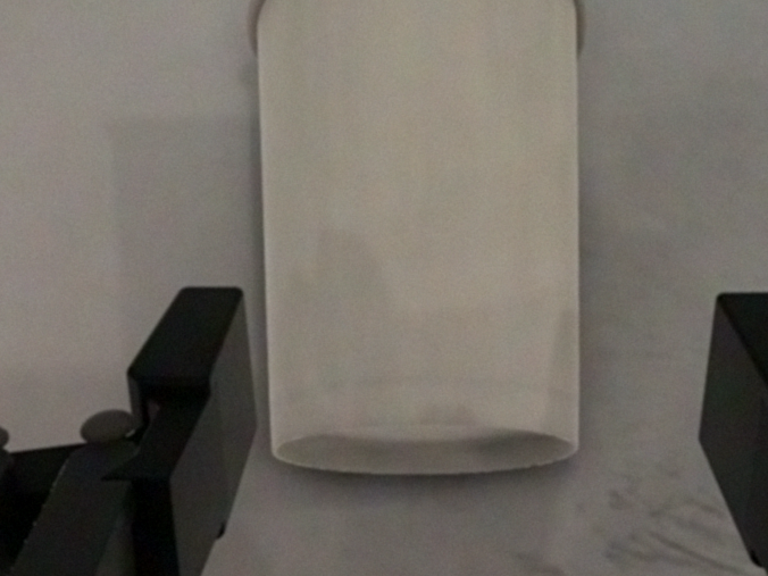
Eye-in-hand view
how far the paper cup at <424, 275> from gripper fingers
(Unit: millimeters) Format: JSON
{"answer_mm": 36}
